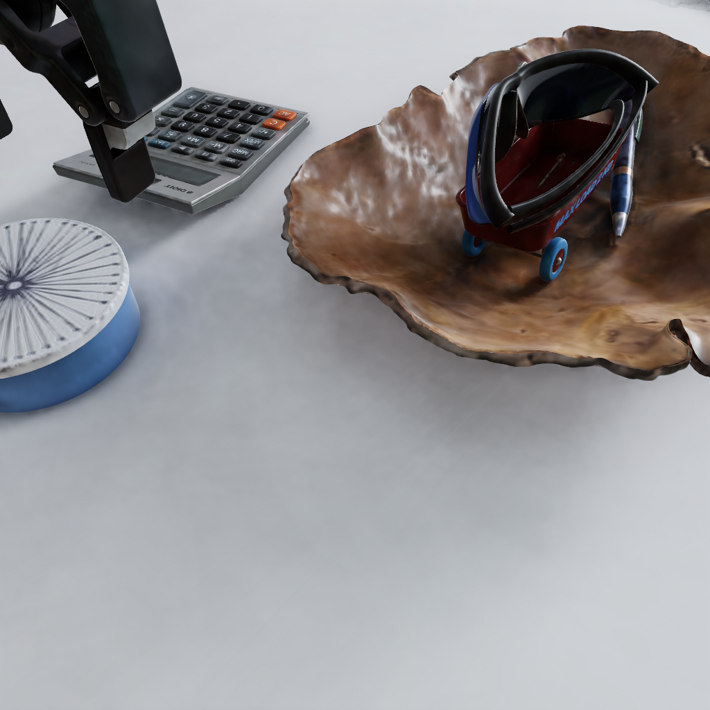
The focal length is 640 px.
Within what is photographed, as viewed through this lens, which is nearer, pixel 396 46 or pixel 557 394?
pixel 557 394

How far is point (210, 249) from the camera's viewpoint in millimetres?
360

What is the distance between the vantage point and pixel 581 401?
11.21 inches

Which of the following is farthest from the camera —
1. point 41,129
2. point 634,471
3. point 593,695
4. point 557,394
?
point 41,129

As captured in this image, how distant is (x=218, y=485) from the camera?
0.858 feet

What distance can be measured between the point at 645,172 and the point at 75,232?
31.9 centimetres

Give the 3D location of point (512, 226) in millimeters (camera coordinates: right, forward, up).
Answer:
(66, 267, 54)

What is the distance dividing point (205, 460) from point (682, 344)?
194mm

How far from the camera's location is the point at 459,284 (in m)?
0.315

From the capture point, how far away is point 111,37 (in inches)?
8.03

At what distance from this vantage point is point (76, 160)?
37.7 centimetres

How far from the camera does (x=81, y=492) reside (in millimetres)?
261

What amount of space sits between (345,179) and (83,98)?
5.63 inches

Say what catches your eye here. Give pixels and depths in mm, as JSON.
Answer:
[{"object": "grey calculator", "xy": [186, 154], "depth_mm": 396}, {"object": "glasses", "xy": [534, 102], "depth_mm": 320}]

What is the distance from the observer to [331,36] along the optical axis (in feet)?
1.778

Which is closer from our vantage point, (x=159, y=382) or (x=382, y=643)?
(x=382, y=643)

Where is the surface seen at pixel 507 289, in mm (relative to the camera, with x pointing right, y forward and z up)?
(75, 313, 32)

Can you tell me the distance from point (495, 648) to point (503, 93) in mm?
225
